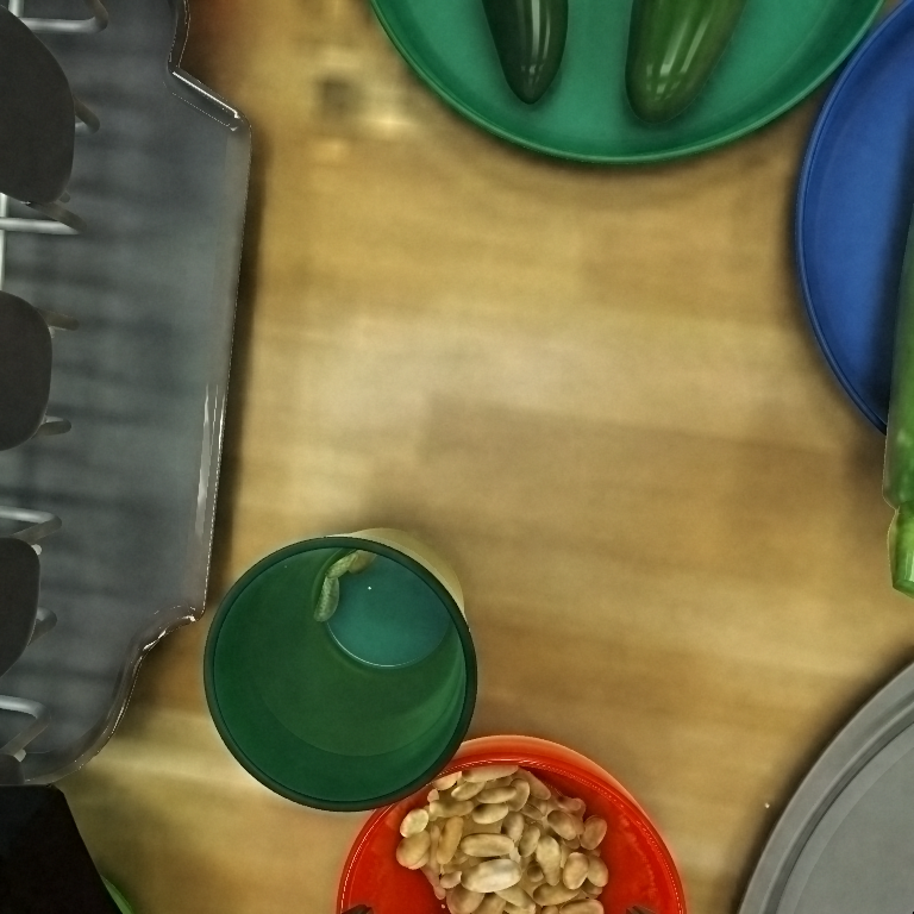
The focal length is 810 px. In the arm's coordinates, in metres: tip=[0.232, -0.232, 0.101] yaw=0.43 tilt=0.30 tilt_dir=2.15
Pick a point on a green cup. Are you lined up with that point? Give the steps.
Green cup: at (290, 725)
Going straight down, the gripper lands at: (510, 654)
Error right in the picture ≈ -0.067 m
Error up in the picture ≈ -0.004 m
Picture right, in the arm's axes = (cos(yaw), sin(yaw)) = (cos(0.43), sin(0.43)) = (0.909, 0.417)
Picture up, in the arm's axes = (-sin(yaw), cos(yaw)) = (-0.417, 0.909)
Move = error right · picture right + error up · picture up = -0.067 · (0.909, 0.417) + (-0.004) · (-0.417, 0.909) = (-0.059, -0.032) m
Goal = tip + move = (0.232, -0.232) + (-0.059, -0.032) = (0.173, -0.264) m
Distance to move = √((-0.059)² + (-0.032)²) = 0.067 m
Lined up (within 0.02 m)? 0.067 ≥ 0.02, so no
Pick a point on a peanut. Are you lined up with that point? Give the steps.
Peanut: at (486, 878)
Going straight down, the gripper lands at: (510, 654)
Error right in the picture ≈ -0.009 m
Error up in the picture ≈ -0.068 m
Picture right, in the arm's axes = (cos(yaw), sin(yaw)) = (cos(0.43), sin(0.43)) = (0.909, 0.417)
Picture up, in the arm's axes = (-sin(yaw), cos(yaw)) = (-0.417, 0.909)
Move = error right · picture right + error up · picture up = -0.009 · (0.909, 0.417) + (-0.068) · (-0.417, 0.909) = (0.020, -0.066) m
Goal = tip + move = (0.232, -0.232) + (0.020, -0.066) = (0.252, -0.298) m
Distance to move = √(0.020² + (-0.066)²) = 0.069 m
Lined up (within 0.02 m)? 0.069 ≥ 0.02, so no
